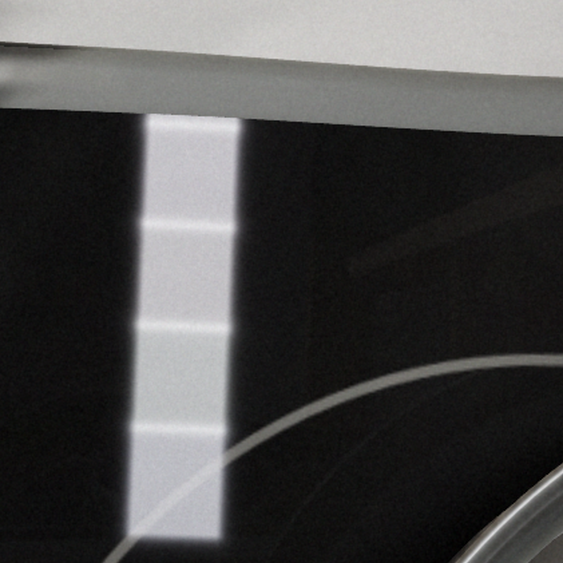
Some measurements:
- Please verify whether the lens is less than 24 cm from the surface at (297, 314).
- Yes.
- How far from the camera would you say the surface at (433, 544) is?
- 11.6 cm.
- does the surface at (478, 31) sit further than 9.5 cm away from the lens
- Yes.
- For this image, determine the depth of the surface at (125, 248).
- 11.4 cm.
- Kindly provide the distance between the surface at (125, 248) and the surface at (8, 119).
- 1.6 cm.
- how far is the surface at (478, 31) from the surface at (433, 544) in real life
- 5.0 cm.
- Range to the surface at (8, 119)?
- 11.3 cm.
